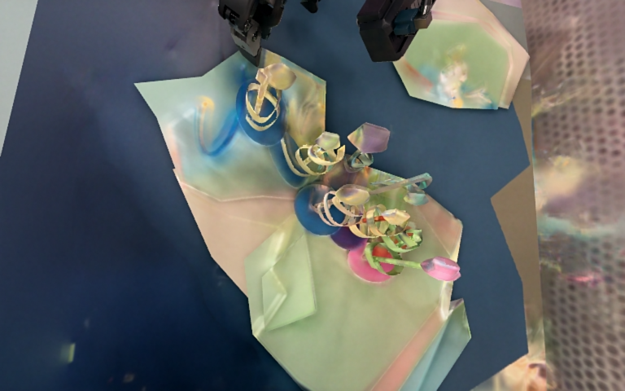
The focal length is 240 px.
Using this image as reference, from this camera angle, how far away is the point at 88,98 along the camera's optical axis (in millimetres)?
223

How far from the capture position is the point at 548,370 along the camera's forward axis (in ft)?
0.941

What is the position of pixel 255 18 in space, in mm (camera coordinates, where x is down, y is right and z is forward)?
(-141, -46, 192)

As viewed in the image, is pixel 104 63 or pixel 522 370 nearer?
pixel 104 63

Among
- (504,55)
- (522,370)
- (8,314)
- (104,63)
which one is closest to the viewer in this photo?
(8,314)

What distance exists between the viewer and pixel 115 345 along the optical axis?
0.206 m

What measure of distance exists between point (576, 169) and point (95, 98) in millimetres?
511

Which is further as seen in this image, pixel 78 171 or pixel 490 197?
pixel 490 197

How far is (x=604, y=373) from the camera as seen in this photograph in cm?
23.9

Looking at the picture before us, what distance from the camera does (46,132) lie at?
8.39 inches

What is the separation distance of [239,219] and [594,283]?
372mm

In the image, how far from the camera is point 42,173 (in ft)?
0.685

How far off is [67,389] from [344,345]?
0.234 metres

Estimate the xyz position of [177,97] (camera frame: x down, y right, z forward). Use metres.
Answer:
(-0.094, -0.128, 0.231)

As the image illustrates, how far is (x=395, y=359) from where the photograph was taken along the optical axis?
248 mm

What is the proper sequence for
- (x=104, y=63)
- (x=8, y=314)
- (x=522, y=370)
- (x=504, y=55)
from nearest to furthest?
(x=8, y=314) < (x=104, y=63) < (x=522, y=370) < (x=504, y=55)

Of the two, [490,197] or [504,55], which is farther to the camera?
[504,55]

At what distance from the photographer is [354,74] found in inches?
11.10

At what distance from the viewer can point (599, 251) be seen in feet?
0.829

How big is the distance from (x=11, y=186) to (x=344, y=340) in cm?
32.4

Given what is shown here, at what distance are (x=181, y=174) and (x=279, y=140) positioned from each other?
9.7cm

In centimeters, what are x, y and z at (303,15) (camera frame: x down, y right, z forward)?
(-20.6, -1.0, 27.7)

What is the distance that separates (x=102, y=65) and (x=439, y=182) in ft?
1.218
